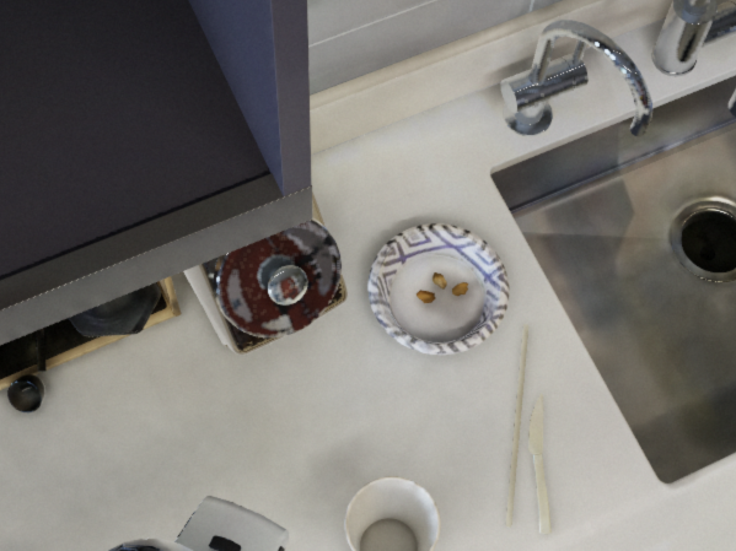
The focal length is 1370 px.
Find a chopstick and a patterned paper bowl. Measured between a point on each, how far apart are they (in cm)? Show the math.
Chopstick: at (522, 376), depth: about 144.9 cm
Patterned paper bowl: at (440, 328), depth: about 147.1 cm
Offset in the image plane: about 9.9 cm
Depth offset = 147.1 - 144.9 = 2.2 cm
Straight-line distance = sqrt(offset in the image plane^2 + depth offset^2) = sqrt(9.9^2 + 2.2^2) = 10.1 cm
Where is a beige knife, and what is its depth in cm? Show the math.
Location: (537, 442)
Edge pixels: (534, 407), (542, 533)
Span in the image = sqrt((542 - 534)^2 + (533 - 407)^2) = 126 px
Actual span: about 13.1 cm
Depth = focal length * actual span / span in the image = 1370 * 13.1 / 126 = 142.4 cm
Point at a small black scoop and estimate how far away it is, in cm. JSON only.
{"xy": [28, 393], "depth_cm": 141.8}
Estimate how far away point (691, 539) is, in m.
1.384
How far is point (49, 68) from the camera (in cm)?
86.3
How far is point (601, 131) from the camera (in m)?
1.625
